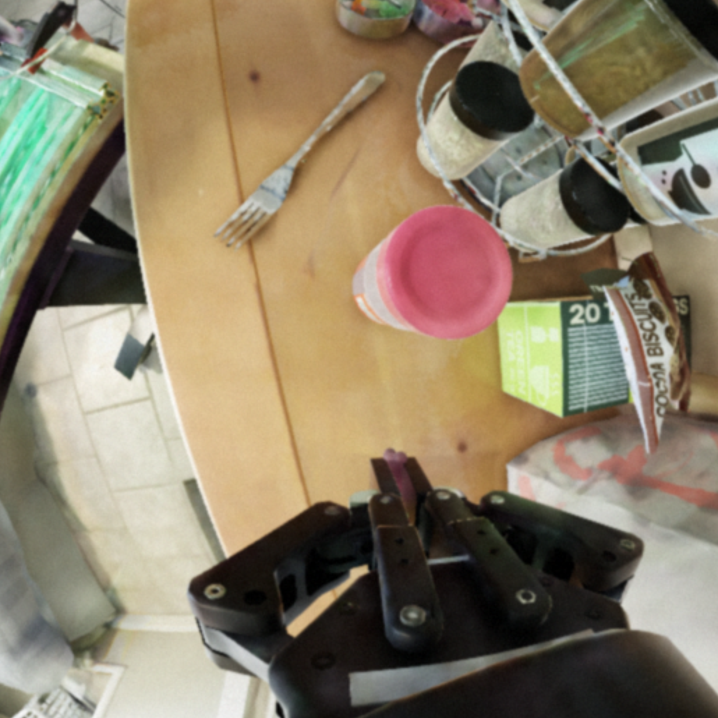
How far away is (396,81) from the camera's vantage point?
0.791 ft

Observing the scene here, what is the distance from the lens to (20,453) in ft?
3.139

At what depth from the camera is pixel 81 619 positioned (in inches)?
38.22

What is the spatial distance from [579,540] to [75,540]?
1.783 metres

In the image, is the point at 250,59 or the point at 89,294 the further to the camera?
the point at 89,294

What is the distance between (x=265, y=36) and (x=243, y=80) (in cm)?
4.9

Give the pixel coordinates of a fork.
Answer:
(280, 179)

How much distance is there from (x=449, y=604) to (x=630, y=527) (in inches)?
6.23

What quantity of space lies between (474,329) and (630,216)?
5.75 inches

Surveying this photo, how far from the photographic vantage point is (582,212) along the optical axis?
163 mm

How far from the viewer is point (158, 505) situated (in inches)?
45.92

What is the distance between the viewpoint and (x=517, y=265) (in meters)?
0.271

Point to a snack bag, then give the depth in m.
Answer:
[648,339], 0.165 m

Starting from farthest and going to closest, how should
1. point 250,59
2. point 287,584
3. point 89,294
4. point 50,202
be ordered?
1. point 89,294
2. point 50,202
3. point 250,59
4. point 287,584

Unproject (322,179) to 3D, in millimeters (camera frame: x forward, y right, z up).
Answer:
(248, -24, 128)

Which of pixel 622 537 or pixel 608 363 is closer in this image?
pixel 622 537

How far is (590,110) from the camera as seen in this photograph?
3.52 inches

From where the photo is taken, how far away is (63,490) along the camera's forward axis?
1.116 m

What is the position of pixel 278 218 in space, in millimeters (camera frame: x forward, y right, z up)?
(249, -55, 99)
